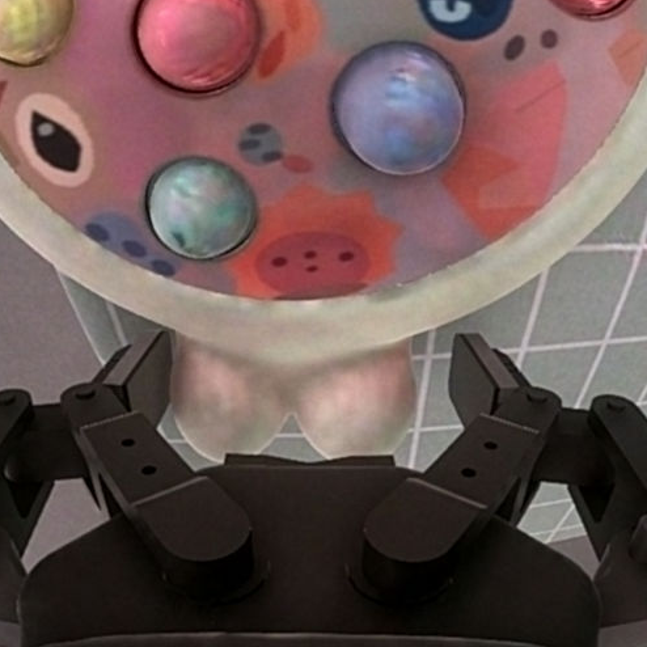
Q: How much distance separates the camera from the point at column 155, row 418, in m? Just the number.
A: 0.131
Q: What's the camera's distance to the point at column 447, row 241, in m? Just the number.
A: 0.099
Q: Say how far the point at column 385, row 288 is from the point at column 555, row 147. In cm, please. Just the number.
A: 4.6
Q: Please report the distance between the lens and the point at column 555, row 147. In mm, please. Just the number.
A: 85
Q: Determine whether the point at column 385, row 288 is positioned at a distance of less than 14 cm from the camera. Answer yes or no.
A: yes
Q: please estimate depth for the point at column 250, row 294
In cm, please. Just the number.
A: 10.8
